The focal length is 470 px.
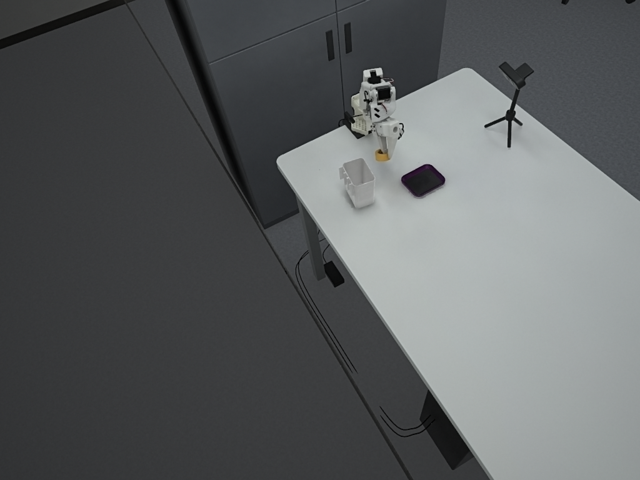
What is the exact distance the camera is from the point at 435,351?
106.4 cm

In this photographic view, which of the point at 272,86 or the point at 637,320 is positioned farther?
the point at 272,86

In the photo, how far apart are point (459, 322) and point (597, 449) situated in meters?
0.356

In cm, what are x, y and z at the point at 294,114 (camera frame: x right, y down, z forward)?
(-9.3, -46.5, 173.7)

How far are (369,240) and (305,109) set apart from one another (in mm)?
719

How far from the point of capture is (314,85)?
1.685 m

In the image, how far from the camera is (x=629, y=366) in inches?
39.46

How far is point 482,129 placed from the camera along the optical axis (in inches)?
56.43

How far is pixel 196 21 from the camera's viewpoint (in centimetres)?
132.0

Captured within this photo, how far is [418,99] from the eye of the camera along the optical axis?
5.046ft

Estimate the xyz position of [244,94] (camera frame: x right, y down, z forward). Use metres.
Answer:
(-0.253, -0.486, 1.568)

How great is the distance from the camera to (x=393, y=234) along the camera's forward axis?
4.110 feet

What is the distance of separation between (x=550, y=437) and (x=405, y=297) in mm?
412

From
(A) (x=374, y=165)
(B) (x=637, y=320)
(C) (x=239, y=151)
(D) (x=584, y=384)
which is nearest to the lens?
(D) (x=584, y=384)

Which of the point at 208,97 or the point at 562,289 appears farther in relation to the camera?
the point at 208,97

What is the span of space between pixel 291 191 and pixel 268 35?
725 mm

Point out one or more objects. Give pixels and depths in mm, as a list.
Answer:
- shallow rectangular container (431, 177): 1344 mm
- white container (359, 184): 1360 mm

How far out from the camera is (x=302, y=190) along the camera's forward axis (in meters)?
1.372
